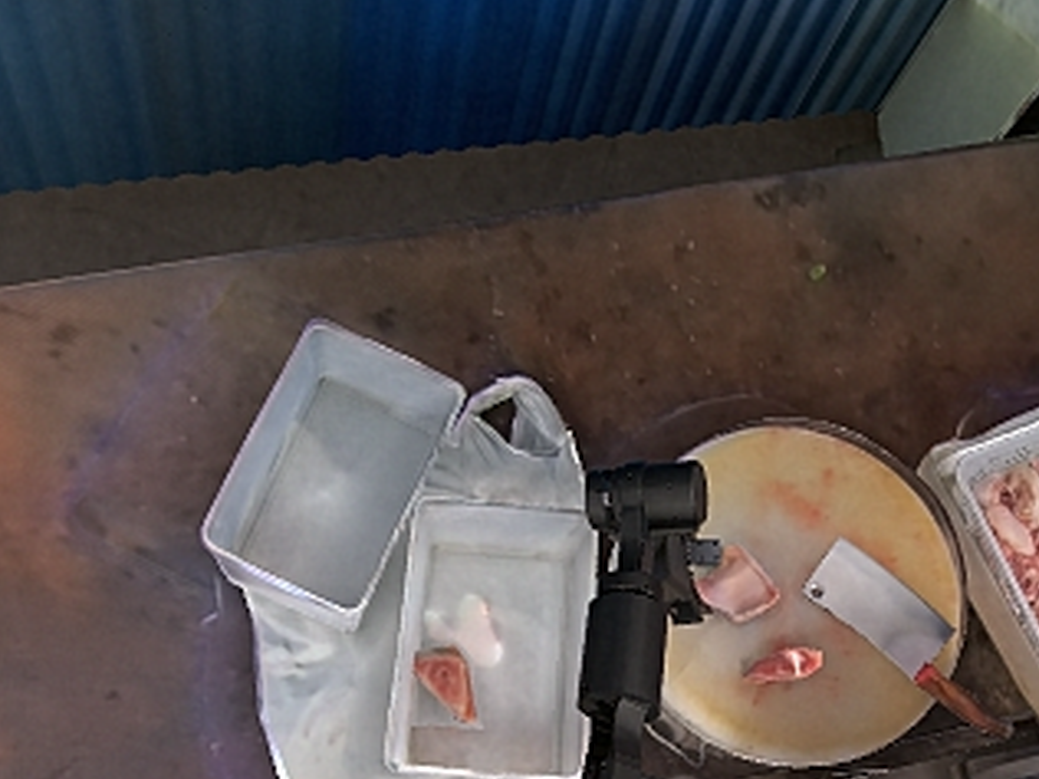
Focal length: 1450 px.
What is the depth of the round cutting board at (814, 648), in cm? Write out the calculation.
True span ≈ 41.2 cm
Edge pixels: (806, 765), (829, 434)
Span in pixels = √((829 − 806)² + (765 − 434)²) = 332 px
Depth = focal length × true span ÷ span in pixels = 1450 × 41.2 ÷ 332 = 179.9 cm
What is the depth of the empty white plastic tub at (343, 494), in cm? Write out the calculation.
True span ≈ 34.0 cm
Edge pixels: (269, 598), (388, 348)
Span in pixels = √((388 − 269)² + (598 − 348)²) = 277 px
Depth = focal length × true span ÷ span in pixels = 1450 × 34.0 ÷ 277 = 178.0 cm
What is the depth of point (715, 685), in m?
1.678
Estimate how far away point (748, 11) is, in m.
2.657
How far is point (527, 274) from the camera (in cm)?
192.8
